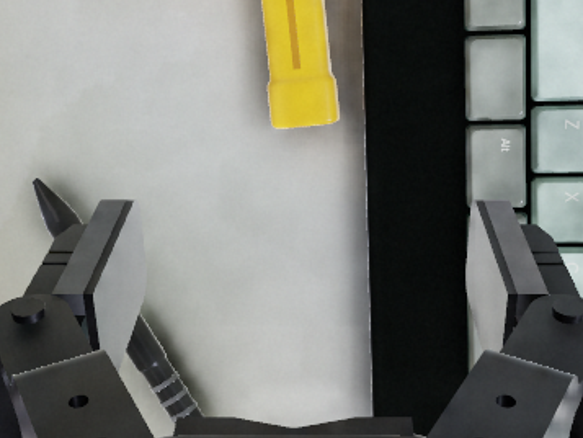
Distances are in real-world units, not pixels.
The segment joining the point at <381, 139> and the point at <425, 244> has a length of three centimetres.
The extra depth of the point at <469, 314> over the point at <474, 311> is six centimetres.
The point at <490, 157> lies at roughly twenty-three centimetres from the camera.
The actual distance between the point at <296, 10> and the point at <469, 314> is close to nine centimetres.
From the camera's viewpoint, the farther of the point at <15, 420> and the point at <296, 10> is the point at <296, 10>.
